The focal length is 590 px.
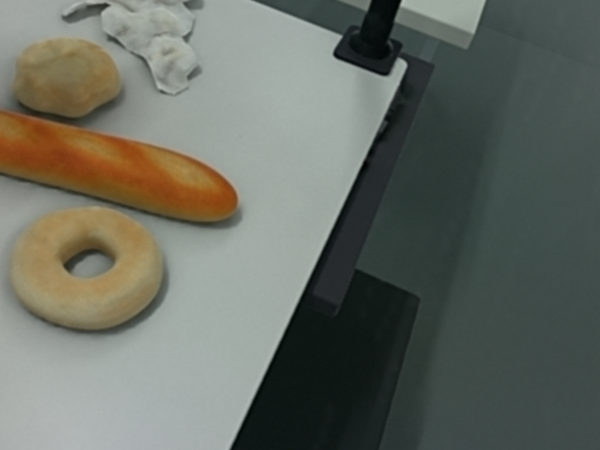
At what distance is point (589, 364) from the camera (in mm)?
1483

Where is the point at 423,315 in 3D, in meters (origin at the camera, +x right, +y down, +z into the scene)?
(0.302, 0.221, 1.468)

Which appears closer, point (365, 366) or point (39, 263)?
point (39, 263)

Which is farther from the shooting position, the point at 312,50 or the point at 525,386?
the point at 525,386

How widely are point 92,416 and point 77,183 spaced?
198 millimetres

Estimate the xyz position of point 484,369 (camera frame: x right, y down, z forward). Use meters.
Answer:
(0.431, 0.338, 1.402)

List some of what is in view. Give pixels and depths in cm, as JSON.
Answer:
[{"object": "light yellow bread roll", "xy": [75, 78], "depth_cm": 54.5}, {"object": "white crumpled scrap", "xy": [147, 16], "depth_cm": 67.3}, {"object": "tan ring bagel", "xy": [31, 268], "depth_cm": 41.3}, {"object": "orange brown baguette", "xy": [177, 176], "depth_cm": 49.1}]

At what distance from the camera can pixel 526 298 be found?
1581mm

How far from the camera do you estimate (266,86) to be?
0.665 m

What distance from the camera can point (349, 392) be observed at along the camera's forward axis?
0.774 metres

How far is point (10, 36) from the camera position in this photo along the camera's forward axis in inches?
24.51

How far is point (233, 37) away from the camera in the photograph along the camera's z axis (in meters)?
0.715

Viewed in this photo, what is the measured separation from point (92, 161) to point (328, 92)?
30.2 cm

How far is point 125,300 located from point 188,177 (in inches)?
4.98

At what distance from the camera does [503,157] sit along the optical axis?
1.975 m

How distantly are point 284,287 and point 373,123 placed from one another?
0.848 feet

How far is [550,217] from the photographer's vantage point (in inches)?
71.83

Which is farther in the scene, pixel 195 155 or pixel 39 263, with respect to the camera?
pixel 195 155
